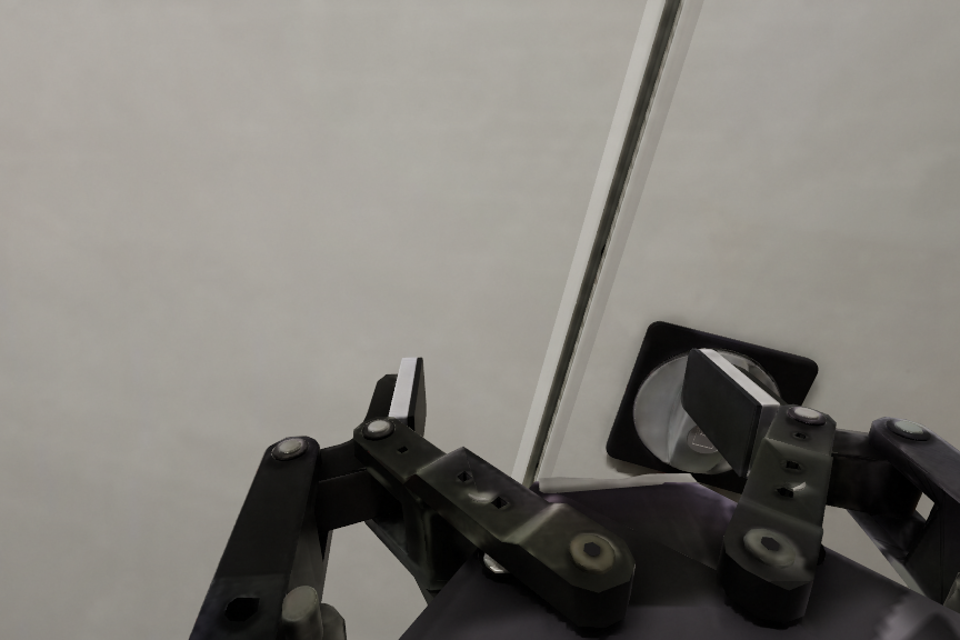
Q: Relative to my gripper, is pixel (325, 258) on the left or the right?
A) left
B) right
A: A
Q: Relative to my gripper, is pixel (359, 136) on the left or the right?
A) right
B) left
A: B
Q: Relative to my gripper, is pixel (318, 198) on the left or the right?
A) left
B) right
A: A
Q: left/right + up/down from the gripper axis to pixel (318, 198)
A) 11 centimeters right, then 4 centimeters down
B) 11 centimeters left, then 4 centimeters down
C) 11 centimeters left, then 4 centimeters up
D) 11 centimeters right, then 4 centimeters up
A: C
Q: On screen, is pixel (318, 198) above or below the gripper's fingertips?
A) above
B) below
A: A
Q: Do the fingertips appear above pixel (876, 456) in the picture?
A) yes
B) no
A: A
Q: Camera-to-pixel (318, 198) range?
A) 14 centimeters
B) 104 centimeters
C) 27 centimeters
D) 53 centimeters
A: C
